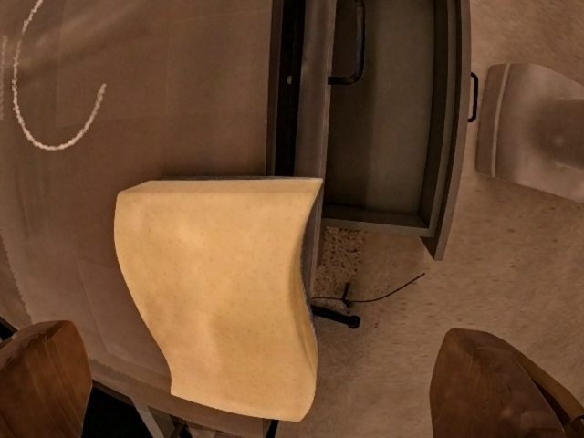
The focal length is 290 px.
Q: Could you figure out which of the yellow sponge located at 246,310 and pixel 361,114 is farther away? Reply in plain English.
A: Between pixel 361,114 and the yellow sponge located at 246,310, the one that lies farther from the camera is pixel 361,114.
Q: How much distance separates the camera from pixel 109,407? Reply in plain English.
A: Along the camera's viewing axis, pixel 109,407 is 84.5 centimetres out.
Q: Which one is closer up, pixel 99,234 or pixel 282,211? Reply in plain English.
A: Comparing pixel 99,234 and pixel 282,211, the smaller distance from the camera belongs to pixel 282,211.
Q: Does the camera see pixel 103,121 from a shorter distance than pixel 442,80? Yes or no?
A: yes
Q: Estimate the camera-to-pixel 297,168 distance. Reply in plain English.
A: In this image, the depth of pixel 297,168 is roughly 22.8 centimetres.
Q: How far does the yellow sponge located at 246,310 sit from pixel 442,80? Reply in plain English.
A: The yellow sponge located at 246,310 lies at a distance from pixel 442,80 of about 52.5 centimetres.
